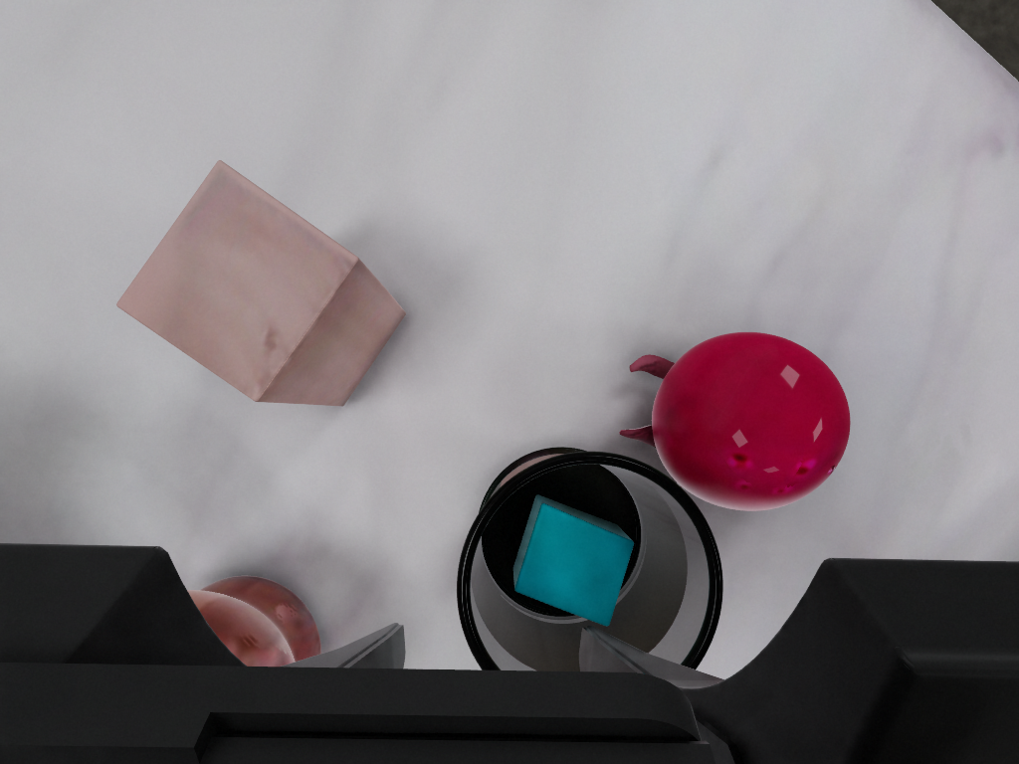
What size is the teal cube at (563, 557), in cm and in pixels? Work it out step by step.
Physical span ~ 4.8 cm
Endpoints: (521, 541), (622, 579)
Apparent span = sqrt((622 - 521)**2 + (579 - 541)**2) = 108 px
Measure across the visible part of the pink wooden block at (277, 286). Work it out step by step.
Physical span ~ 6.0 cm
Endpoints: (215, 374), (318, 229)
Apparent span = sqrt((318 - 215)**2 + (374 - 229)**2) = 178 px
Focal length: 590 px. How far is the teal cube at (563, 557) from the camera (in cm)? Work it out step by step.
Distance = focal length * physical span / apparent span = 590 * 4.8 / 108 = 26.2 cm
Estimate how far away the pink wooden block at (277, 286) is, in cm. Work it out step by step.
Distance = focal length * physical span / apparent span = 590 * 6.0 / 178 = 19.9 cm
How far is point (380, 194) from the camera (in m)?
0.306
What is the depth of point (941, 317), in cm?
31.0
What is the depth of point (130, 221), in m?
0.303
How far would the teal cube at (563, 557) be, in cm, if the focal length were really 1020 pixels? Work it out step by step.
Distance = focal length * physical span / apparent span = 1020 * 4.8 / 108 = 45.3 cm
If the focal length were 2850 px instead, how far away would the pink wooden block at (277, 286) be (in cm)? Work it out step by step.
Distance = focal length * physical span / apparent span = 2850 * 6.0 / 178 = 96.1 cm
